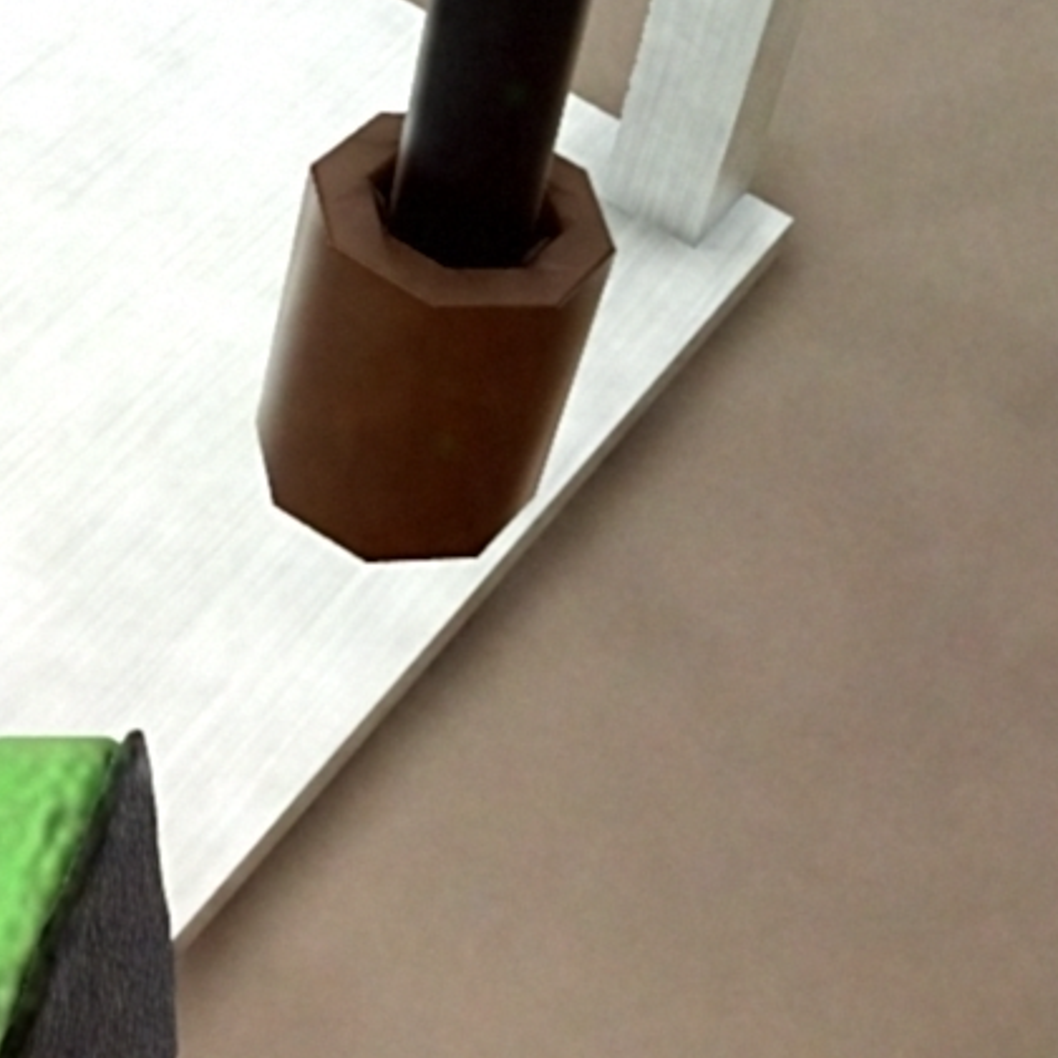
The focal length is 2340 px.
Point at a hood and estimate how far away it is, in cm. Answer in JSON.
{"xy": [416, 391], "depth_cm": 20.3}
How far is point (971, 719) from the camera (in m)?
0.368
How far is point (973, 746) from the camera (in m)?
0.365
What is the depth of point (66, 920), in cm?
10.8
